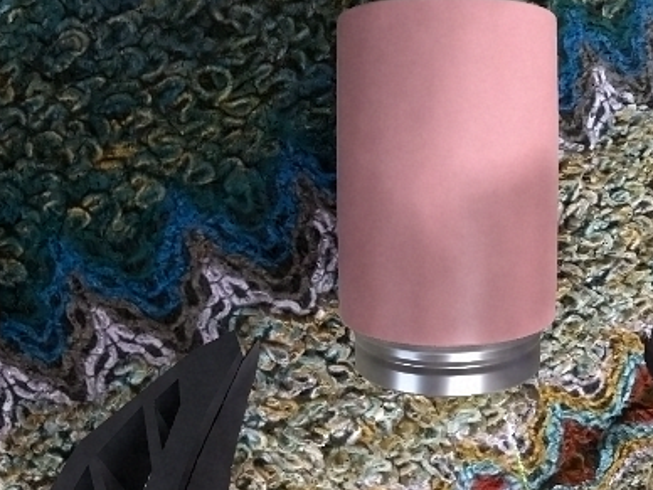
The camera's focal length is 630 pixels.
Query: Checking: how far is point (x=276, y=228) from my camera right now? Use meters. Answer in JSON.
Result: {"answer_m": 0.212}
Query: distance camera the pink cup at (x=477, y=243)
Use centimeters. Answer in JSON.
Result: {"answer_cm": 15.5}
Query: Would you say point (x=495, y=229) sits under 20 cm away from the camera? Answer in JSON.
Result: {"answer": true}
